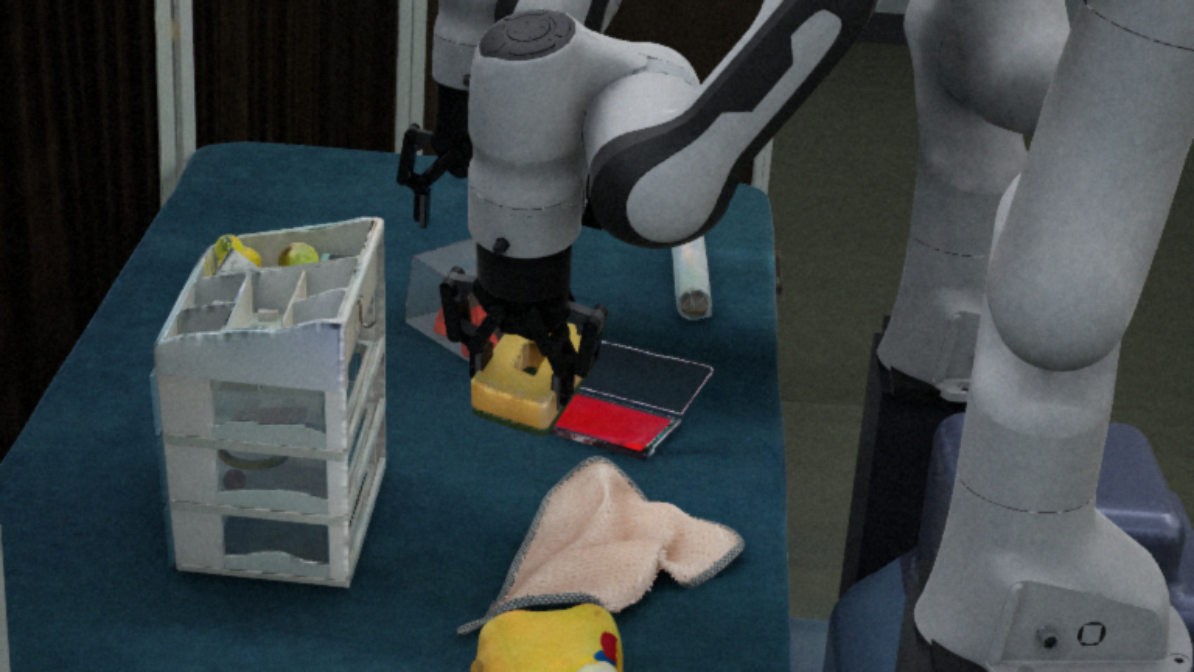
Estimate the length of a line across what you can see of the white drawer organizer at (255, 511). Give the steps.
Actual size: about 30.6 cm
Edge pixels: (267, 232), (267, 580)
Size in the image = 580 - 232 = 348 px
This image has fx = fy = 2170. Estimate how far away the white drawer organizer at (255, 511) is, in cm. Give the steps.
Depth = focal length * actual size / size in the image = 2170 * 30.6 / 348 = 190.8 cm
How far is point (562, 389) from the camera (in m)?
1.768
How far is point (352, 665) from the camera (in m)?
1.693
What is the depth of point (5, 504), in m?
1.876
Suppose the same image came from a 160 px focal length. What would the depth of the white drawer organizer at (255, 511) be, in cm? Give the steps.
Depth = focal length * actual size / size in the image = 160 * 30.6 / 348 = 14.1 cm
